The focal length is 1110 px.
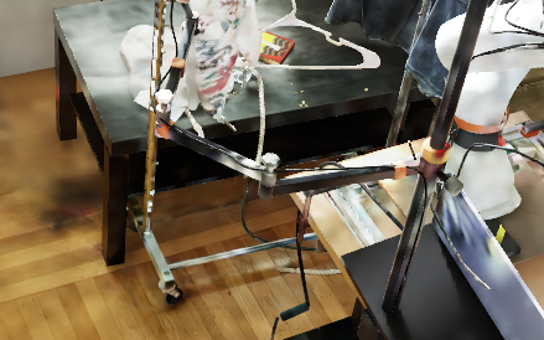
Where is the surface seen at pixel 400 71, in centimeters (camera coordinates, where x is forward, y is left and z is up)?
(302.3, -35.0, 26.8)

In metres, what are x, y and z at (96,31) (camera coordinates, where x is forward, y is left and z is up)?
(2.990, 0.471, 0.370)

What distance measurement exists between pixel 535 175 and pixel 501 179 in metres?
0.172

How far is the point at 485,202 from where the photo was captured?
217.7 cm

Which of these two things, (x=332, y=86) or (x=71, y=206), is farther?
(x=71, y=206)

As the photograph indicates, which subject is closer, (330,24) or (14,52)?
(330,24)

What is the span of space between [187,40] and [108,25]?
1.242 metres

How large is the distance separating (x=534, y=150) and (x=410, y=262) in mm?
609

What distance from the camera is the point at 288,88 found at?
2913 millimetres

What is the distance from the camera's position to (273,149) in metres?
3.090

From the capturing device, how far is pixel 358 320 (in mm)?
2734

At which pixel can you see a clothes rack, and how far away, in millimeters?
(145, 225), 2897 millimeters

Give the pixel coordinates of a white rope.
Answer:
(244, 71)

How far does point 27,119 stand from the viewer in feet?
11.076

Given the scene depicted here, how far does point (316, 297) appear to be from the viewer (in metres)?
3.006

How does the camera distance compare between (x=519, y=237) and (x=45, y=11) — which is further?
(x=45, y=11)

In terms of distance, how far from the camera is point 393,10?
2964mm

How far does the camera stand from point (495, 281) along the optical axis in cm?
194.8

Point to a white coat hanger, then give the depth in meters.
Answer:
(369, 55), 2.547 meters

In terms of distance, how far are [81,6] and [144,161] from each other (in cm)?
46.6
